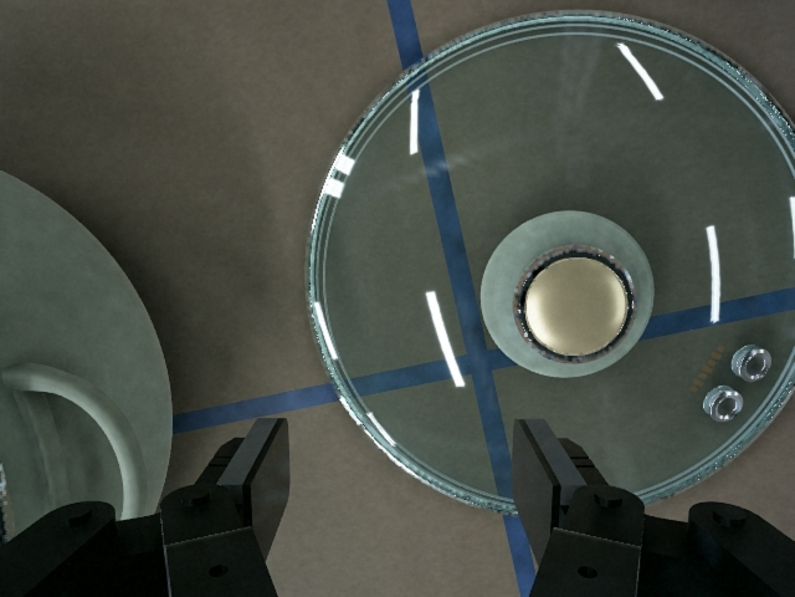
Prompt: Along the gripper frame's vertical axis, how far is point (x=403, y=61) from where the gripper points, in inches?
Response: It's 5 in up.

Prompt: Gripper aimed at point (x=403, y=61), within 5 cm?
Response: no

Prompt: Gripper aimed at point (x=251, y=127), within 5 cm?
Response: no

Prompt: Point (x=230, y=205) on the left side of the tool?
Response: yes

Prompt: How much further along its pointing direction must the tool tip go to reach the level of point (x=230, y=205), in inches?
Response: Something like 6 in.

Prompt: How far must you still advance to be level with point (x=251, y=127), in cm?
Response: Point (x=251, y=127) is 16 cm ahead.

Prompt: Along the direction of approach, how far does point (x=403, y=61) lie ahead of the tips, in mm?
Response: 154 mm from the fingertips.

